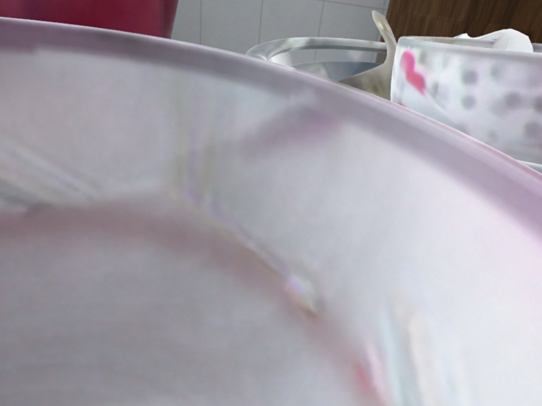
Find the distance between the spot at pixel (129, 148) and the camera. 3.2 inches
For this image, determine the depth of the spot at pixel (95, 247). 3.6 inches
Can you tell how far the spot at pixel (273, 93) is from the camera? 2.5 inches
